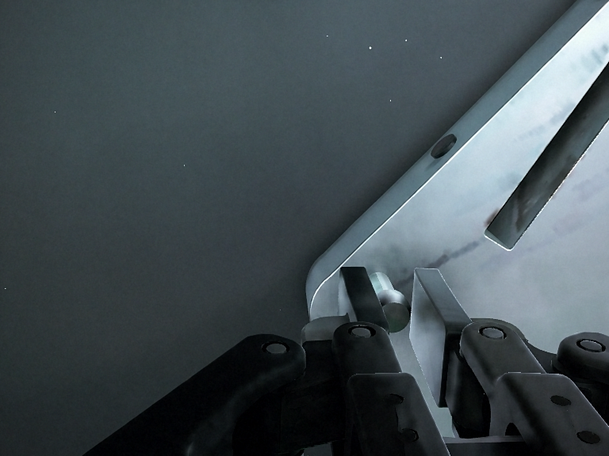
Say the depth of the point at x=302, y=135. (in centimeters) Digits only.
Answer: 19.2
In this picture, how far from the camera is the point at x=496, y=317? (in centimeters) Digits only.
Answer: 19.0
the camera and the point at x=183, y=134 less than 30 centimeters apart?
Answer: yes
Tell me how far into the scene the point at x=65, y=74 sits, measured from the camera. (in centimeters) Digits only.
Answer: 18.3
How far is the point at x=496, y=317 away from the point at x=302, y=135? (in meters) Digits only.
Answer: 0.085
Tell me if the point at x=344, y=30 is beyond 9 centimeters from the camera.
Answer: yes
